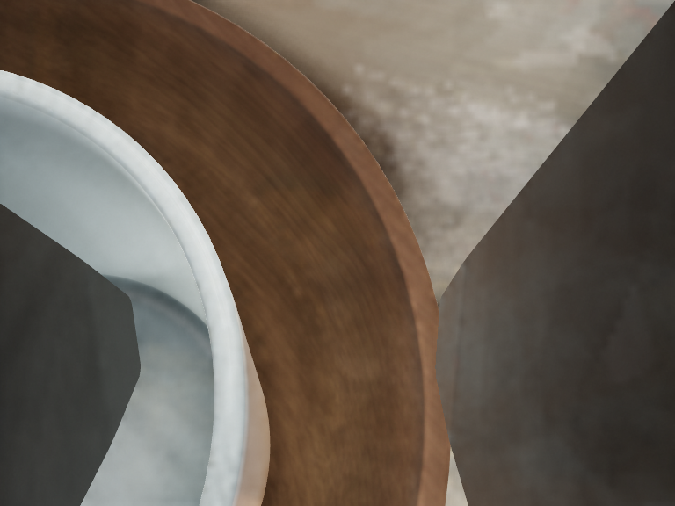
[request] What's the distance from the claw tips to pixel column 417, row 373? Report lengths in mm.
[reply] Around 46 mm to pixel column 417, row 373.
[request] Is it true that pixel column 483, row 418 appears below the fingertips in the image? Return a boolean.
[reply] True.
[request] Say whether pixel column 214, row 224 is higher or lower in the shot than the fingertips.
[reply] Pixel column 214, row 224 is higher in the shot.
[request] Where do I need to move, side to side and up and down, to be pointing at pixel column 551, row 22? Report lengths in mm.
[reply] Move the gripper 47 mm to the right and 30 mm up.
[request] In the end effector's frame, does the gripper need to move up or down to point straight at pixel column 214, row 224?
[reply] To aim directly at pixel column 214, row 224, the end effector must shift, in its own frame, down.
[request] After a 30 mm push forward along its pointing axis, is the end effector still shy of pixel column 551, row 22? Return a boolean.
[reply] True
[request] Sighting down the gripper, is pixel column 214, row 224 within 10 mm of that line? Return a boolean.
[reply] False
